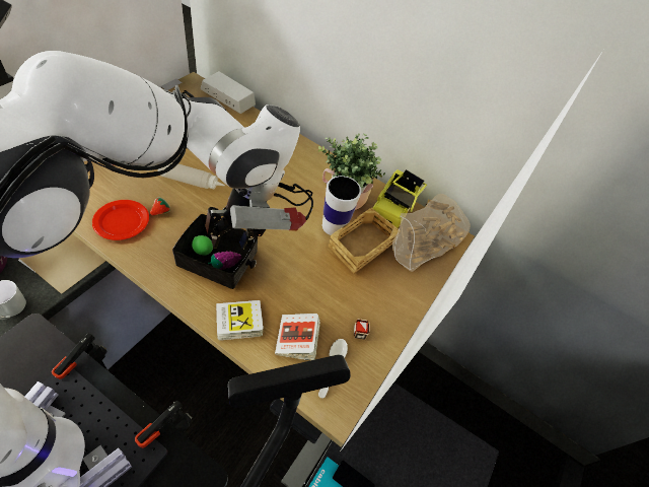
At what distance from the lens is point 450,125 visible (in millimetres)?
1169

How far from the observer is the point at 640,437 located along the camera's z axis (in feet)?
4.815

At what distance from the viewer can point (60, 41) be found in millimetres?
1140

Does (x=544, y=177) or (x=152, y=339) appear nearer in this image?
(x=544, y=177)

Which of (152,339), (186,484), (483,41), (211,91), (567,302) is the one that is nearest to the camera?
(186,484)

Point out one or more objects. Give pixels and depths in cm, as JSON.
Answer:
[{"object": "yellow toy", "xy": [393, 191], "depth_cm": 124.0}, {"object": "white book", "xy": [300, 329], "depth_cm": 98.9}, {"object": "wooden crate", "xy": [363, 231], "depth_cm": 123.3}, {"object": "white tumbler", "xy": [335, 208], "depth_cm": 111.0}, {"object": "red plate", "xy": [120, 223], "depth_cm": 112.8}]

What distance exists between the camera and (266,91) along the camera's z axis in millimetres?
1504

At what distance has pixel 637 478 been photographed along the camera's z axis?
1693 millimetres

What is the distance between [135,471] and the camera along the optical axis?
83.2 cm

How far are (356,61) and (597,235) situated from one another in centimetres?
80.4

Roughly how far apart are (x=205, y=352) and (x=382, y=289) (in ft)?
3.113

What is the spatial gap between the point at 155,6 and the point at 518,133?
1132 millimetres

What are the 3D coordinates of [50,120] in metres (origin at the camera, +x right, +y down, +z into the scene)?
(-0.257, -0.115, 0.401)

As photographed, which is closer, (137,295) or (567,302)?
(567,302)

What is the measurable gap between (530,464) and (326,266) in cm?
124.4

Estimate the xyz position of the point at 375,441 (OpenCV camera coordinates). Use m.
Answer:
(0.131, 0.505, 1.092)

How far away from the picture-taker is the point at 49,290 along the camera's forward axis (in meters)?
1.211

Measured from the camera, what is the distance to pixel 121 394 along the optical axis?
924 mm
